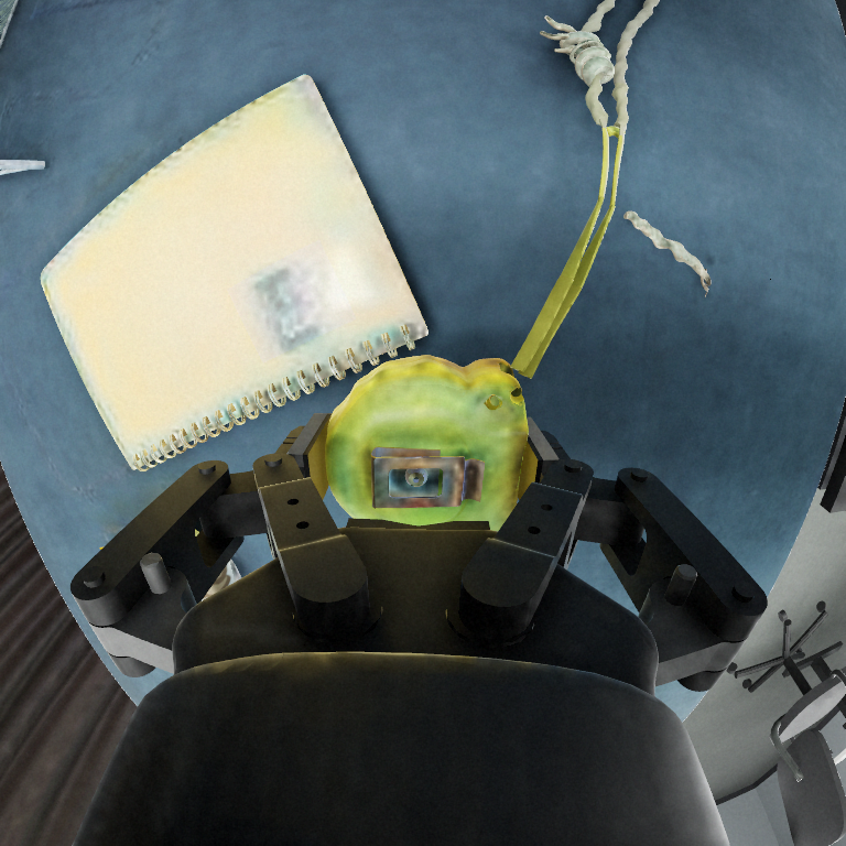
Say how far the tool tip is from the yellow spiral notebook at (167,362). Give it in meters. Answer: 0.152 m.
